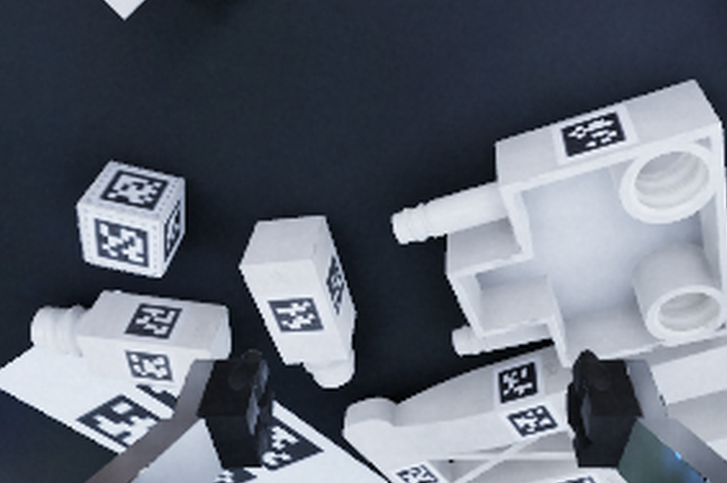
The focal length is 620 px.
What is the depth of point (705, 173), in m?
0.207
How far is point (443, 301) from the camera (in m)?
0.293
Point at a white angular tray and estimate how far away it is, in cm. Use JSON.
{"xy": [638, 253], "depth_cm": 25.9}
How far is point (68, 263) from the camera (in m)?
0.287
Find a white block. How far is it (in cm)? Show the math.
Position in the image: (304, 314)
Endpoints: (262, 316), (346, 288)
Size in the image = √((346 - 262)² + (316 - 288)²) = 89 px
Actual size ≈ 3.8 cm
Distance from the camera = focal length · actual size / size in the image = 620 · 3.8 / 89 = 26.5 cm
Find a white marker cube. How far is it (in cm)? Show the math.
Position in the image: (147, 222)
Endpoints: (77, 207), (184, 232)
Size in the image = √((184 - 77)² + (232 - 207)²) = 110 px
Actual size ≈ 4.2 cm
Distance from the camera = focal length · actual size / size in the image = 620 · 4.2 / 110 = 23.7 cm
